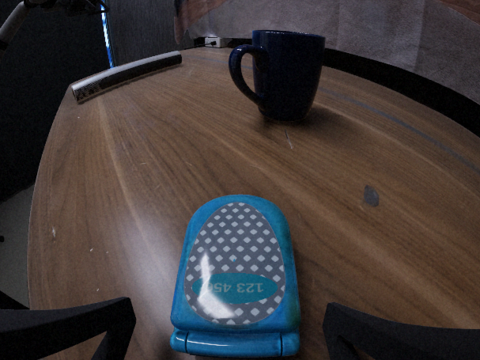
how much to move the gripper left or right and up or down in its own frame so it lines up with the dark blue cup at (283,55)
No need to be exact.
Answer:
2 inches to the right, then 7 inches up
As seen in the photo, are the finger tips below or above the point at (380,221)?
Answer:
below
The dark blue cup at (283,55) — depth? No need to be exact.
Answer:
7 inches
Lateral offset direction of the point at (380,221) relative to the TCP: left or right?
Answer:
right
